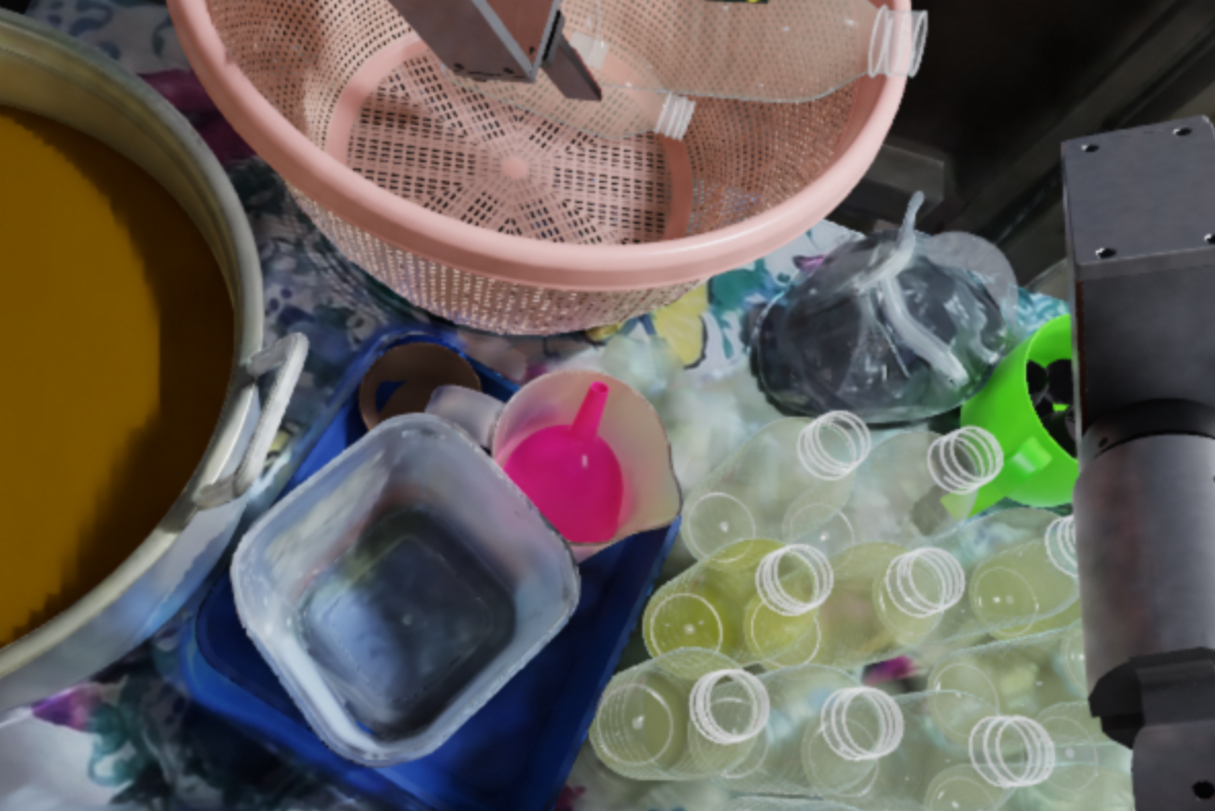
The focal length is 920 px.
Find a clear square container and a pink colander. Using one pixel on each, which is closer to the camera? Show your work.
Clear square container: at (323, 594), depth ≈ 54.6 cm
Pink colander: at (263, 128), depth ≈ 40.8 cm
Depths: 40.8 < 54.6
Closer: pink colander
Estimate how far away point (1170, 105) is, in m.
0.719
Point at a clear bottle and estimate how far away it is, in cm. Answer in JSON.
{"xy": [746, 50], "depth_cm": 43.9}
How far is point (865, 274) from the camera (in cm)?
61.8
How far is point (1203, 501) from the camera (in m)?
0.253
